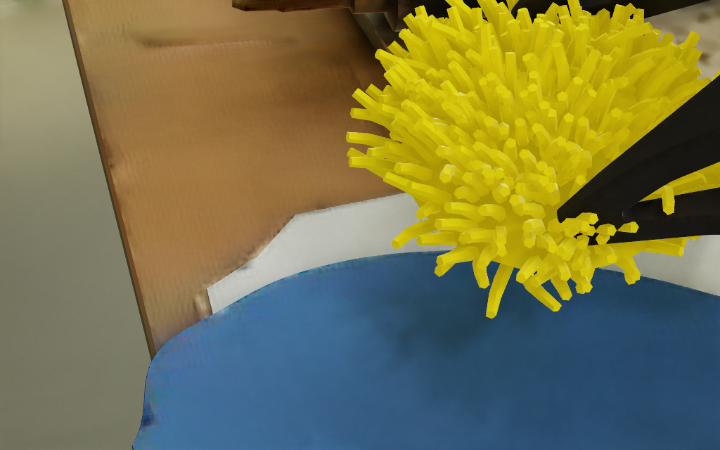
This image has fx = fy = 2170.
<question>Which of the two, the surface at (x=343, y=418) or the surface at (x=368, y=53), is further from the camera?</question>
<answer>The surface at (x=368, y=53) is further away.</answer>
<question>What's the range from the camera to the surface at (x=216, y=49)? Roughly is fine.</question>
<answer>It's about 0.66 meters away.</answer>
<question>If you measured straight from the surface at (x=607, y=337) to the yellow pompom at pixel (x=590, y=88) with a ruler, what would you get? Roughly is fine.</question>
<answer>Best guess: 0.08 meters.</answer>
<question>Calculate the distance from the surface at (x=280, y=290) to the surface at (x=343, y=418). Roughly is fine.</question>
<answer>They're about 0.05 meters apart.</answer>
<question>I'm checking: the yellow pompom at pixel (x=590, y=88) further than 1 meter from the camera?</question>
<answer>no</answer>
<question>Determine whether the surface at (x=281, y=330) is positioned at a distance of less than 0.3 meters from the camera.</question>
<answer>no</answer>
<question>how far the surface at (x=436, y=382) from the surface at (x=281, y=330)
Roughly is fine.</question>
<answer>Close to 0.05 meters.</answer>
